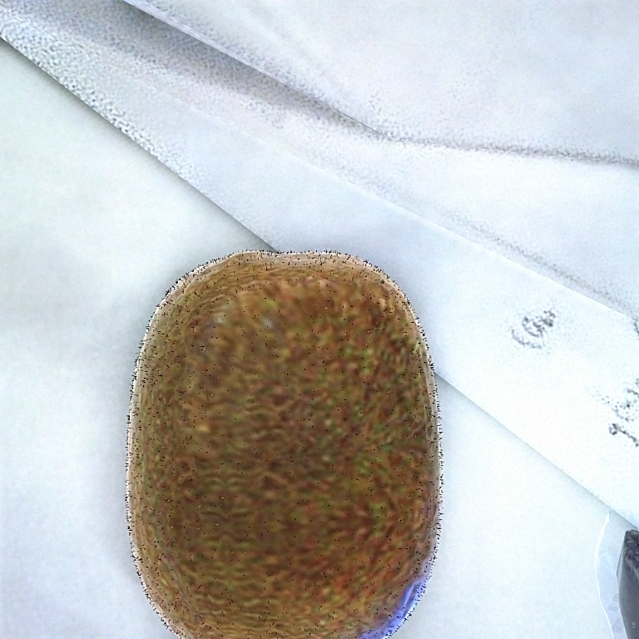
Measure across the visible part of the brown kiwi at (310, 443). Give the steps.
Real span ≈ 5.0 cm
Edges: (127, 443), (442, 443)
Apparent span = 442 - 127 = 315 px
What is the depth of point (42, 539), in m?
0.155
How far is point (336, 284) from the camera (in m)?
0.113
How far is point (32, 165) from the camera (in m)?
0.159
